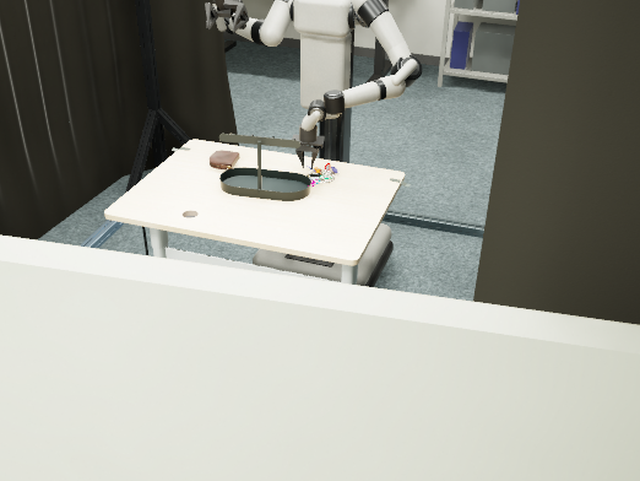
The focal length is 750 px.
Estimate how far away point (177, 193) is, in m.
2.377
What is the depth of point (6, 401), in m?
1.031
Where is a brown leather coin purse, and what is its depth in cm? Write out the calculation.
Pixel: (227, 156)
Edges: (208, 159), (239, 159)
Apparent span = 239 - 208 = 31 px
True span ~ 10.3 cm
Depth = focal length * true span / apparent span = 750 * 10.3 / 31 = 249.2 cm
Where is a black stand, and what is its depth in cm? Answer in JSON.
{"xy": [255, 187], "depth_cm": 242.0}
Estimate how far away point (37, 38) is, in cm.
325.5
